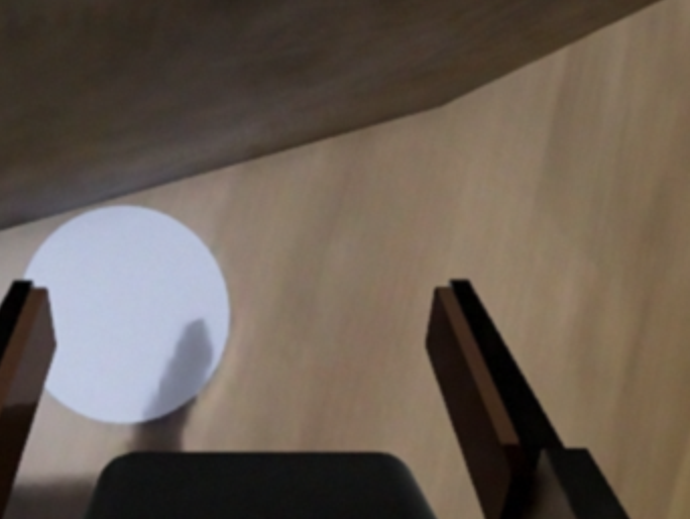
**Looking at this photo, what's the depth of the white round disc at x=146, y=309, in inches? Just the number.**
10.1

**Which is farther out, point x=660, y=265 or point x=350, y=97?**
point x=660, y=265

**delta depth point x=586, y=106 vs point x=249, y=71, in inches? Just the number.**
9.8

**How distant is the white round disc at x=146, y=309 from point x=249, y=71, in inches? Just the number.**
5.5

**Give the 3D distance separating point x=523, y=404 and point x=350, y=97. Measure in inches. Just the number.**
4.8

**What's the range from the camera to point x=527, y=404, in inches? Just the number.**
4.7

**Length of the straight line joining point x=660, y=265 and point x=3, y=174, in inches? Just the number.**
13.4

**Is point x=3, y=174 out past 2.8 inches from the camera? Write 1 for yes and 0 for no.**
1

